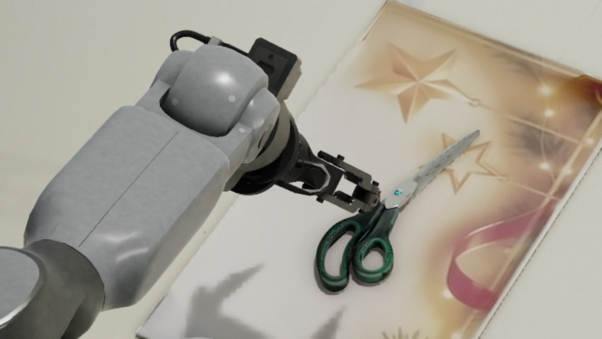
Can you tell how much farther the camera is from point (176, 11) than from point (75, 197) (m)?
About 0.77 m.
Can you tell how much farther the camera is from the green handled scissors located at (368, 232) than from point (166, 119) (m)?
About 0.44 m.
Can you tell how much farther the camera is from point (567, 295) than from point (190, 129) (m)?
About 0.39 m.
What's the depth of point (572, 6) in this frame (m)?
About 2.39 m.
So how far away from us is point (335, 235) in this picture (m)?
About 2.19 m.
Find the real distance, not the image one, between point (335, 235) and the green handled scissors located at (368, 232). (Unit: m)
About 0.03 m.
